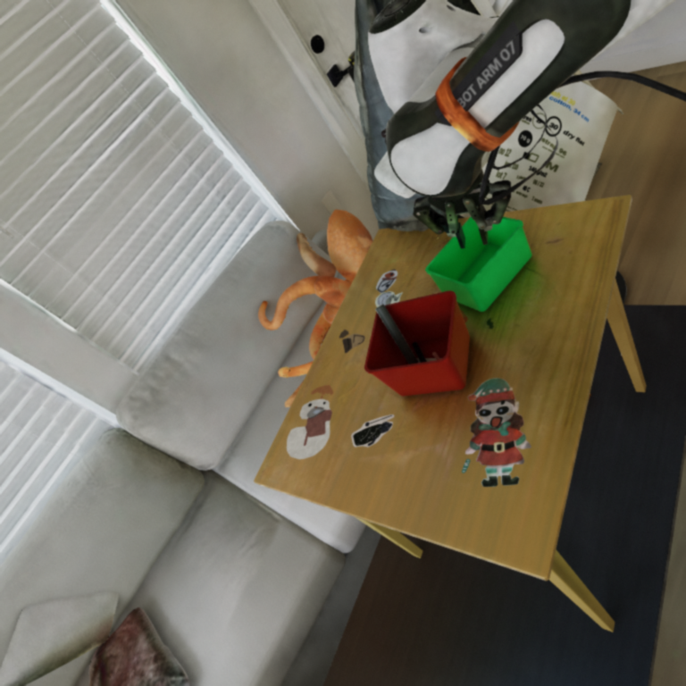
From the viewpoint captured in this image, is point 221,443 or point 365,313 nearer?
point 365,313

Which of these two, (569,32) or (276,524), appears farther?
(276,524)

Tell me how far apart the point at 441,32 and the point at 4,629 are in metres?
1.740

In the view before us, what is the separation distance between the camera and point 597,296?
725mm

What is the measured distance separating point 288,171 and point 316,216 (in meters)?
0.230

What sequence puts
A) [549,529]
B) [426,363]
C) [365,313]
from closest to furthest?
[549,529] < [426,363] < [365,313]

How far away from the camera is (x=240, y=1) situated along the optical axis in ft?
5.898

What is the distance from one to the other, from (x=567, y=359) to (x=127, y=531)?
1.408 metres

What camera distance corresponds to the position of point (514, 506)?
2.014 feet

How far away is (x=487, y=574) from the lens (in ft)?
3.563

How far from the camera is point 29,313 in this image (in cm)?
149.1

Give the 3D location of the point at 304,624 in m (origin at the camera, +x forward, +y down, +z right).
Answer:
(1.335, 0.749, -0.103)

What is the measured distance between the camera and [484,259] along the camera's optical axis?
88.7 centimetres

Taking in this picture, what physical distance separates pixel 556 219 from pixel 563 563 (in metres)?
0.545

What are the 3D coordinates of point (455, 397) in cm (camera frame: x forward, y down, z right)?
(75.3, 8.2, 16.8)

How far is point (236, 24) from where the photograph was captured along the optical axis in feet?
5.905

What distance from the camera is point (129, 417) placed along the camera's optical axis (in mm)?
1553
